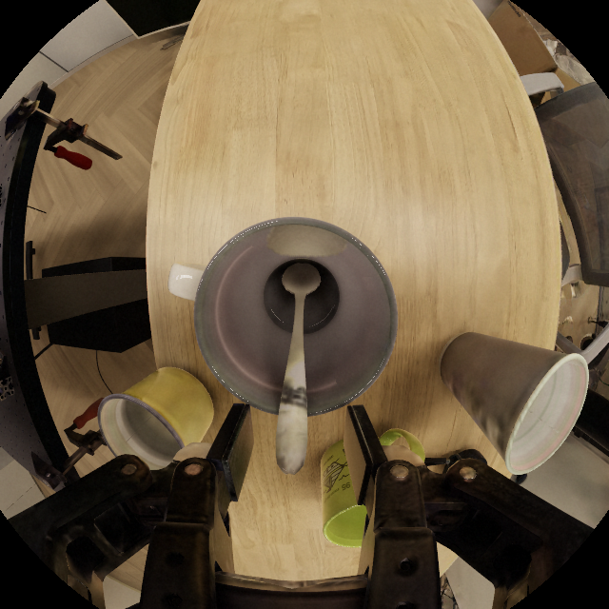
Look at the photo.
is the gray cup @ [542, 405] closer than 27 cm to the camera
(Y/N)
Y
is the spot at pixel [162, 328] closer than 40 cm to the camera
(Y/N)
Y
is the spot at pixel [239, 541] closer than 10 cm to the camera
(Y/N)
N
